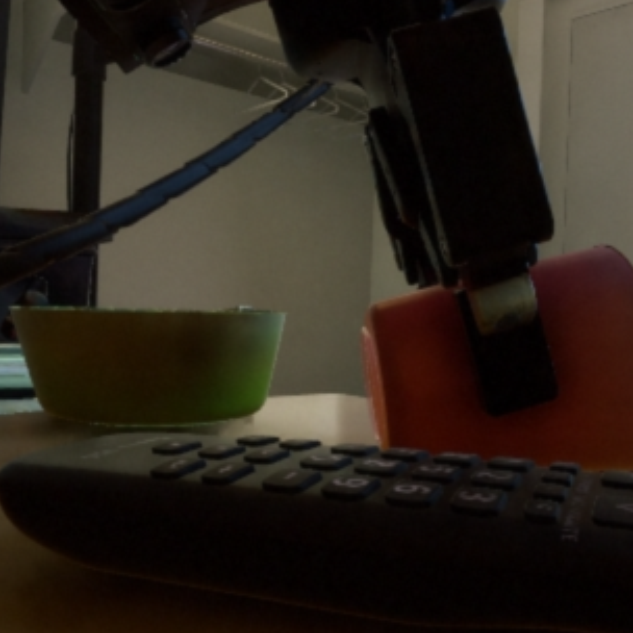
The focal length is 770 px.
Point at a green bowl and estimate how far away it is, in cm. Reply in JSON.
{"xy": [169, 357], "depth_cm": 29.7}
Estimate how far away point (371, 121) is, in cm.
23.6
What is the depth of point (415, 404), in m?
0.226
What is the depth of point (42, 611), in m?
0.126
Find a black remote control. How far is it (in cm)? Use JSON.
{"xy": [461, 529], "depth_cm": 11.1}
